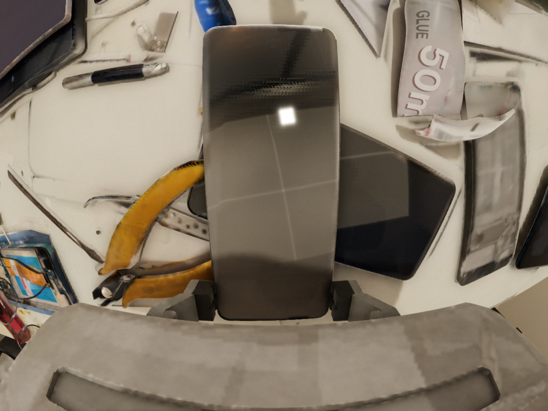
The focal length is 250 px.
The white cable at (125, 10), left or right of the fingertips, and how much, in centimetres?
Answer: 9.3 centimetres left.
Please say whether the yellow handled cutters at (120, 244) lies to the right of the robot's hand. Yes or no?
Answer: No.
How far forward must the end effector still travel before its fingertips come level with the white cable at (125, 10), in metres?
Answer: Roughly 0.010 metres.
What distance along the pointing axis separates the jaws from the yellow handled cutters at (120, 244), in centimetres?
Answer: Roughly 0.7 centimetres.
